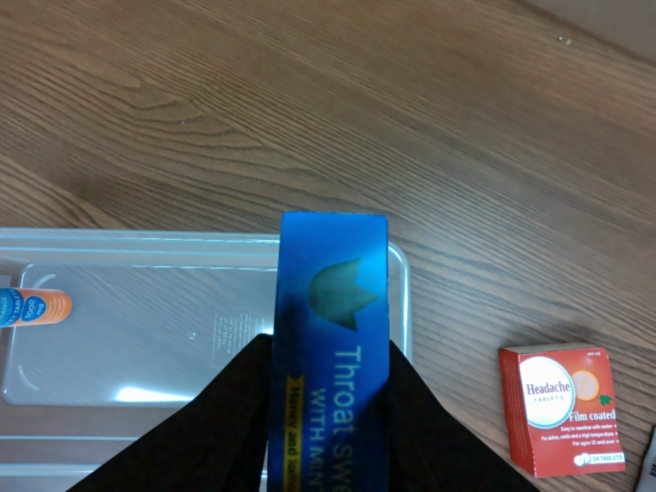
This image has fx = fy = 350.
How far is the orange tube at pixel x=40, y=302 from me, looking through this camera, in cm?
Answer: 25.6 centimetres.
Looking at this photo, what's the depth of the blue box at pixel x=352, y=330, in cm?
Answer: The depth is 7.7 centimetres.
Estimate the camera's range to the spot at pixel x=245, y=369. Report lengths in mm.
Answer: It's about 77 millimetres away.
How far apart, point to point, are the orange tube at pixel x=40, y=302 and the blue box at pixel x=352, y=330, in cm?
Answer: The distance is about 28.2 centimetres.
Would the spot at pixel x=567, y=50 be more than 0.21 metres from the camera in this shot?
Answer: Yes
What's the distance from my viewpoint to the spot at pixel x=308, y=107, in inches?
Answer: Roughly 12.9 inches.
